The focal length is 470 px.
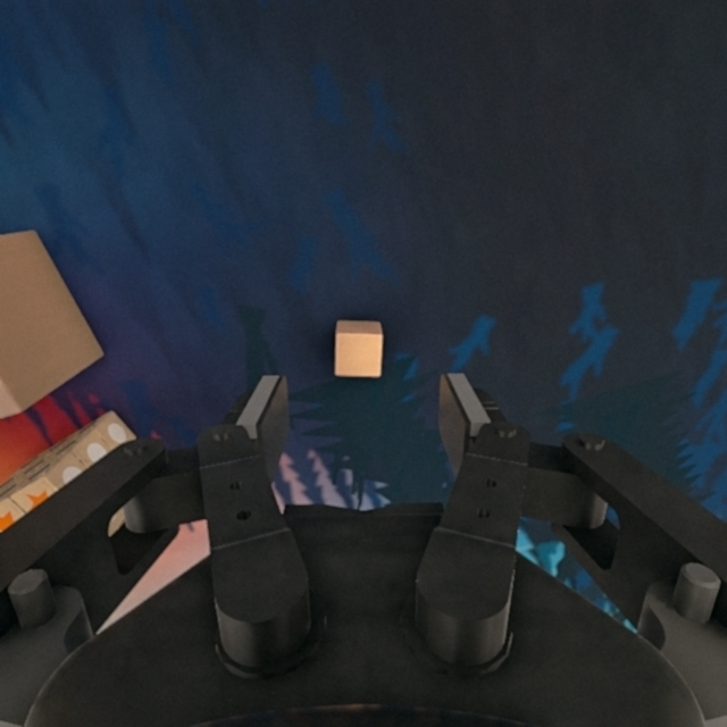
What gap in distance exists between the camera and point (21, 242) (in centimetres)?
19.0

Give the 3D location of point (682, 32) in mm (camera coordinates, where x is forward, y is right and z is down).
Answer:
(181, 123, -127)

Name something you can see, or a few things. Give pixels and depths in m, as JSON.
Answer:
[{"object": "tiny wooden block", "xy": [367, 347], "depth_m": 0.202}]

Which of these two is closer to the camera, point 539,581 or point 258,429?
point 539,581

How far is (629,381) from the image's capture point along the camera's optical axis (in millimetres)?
233

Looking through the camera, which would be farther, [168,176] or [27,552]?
[168,176]

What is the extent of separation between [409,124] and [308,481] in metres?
0.176

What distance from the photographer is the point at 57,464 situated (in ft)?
0.616

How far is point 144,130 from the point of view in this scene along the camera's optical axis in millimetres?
188

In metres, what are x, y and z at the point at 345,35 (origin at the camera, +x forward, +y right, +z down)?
(0.178, -0.007, -0.124)

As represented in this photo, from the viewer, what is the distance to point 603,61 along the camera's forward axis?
0.602 ft

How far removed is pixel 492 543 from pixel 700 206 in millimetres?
208

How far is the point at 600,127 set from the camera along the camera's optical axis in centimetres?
19.2

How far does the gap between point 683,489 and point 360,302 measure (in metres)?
0.205

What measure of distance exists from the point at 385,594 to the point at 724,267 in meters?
0.229

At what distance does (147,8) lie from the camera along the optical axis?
0.569 ft

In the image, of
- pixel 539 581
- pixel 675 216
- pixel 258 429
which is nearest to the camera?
pixel 539 581

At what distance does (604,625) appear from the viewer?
0.213 feet
